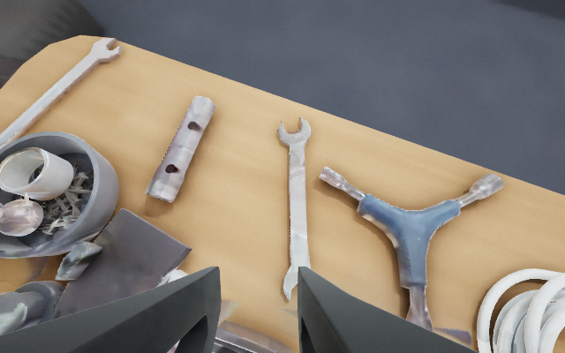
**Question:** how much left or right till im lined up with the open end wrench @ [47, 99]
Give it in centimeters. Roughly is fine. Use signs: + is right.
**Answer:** -17

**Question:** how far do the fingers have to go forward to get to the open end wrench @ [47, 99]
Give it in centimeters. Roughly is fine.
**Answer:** 13

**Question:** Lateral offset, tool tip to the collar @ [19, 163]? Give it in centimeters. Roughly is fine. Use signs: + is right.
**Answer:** -15

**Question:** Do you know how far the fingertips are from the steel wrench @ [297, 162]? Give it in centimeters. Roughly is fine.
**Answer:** 11

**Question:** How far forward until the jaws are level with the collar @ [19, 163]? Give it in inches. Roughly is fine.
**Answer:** 3

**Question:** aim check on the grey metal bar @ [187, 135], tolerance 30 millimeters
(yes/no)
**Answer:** No.

